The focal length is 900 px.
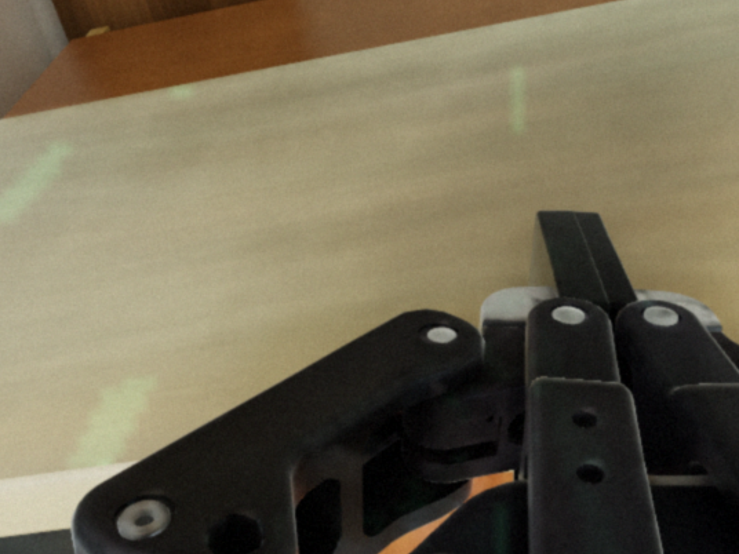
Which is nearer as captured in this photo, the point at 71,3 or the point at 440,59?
the point at 440,59

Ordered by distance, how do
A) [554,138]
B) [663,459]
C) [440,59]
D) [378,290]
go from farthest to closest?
[440,59]
[554,138]
[378,290]
[663,459]

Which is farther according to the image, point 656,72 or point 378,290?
point 656,72

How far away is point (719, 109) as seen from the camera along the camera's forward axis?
0.768 ft

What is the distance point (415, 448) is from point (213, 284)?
0.100 m

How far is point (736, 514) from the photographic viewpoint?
91 millimetres

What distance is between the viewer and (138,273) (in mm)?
226

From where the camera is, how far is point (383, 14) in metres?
0.678

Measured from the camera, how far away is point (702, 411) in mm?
99

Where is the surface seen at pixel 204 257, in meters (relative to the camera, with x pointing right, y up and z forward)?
(-0.041, 0.005, 0.226)

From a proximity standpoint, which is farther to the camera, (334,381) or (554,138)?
(554,138)

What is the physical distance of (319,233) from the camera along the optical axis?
0.733 feet

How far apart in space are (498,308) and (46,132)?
0.242 metres

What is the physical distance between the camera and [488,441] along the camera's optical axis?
0.416 feet

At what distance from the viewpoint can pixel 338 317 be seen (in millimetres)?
191

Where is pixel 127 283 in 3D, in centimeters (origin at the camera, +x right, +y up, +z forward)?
(-6.0, -0.2, 22.3)

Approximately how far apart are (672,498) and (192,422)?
10.1cm

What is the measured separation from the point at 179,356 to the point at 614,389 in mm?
113

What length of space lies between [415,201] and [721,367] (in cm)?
12.2

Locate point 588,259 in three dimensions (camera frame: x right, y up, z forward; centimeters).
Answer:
(3.5, 0.3, 14.6)

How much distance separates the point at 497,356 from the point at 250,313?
87 millimetres

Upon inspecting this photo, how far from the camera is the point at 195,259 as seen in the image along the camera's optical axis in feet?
0.740

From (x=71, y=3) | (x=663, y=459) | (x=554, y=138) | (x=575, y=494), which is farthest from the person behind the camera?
(x=71, y=3)
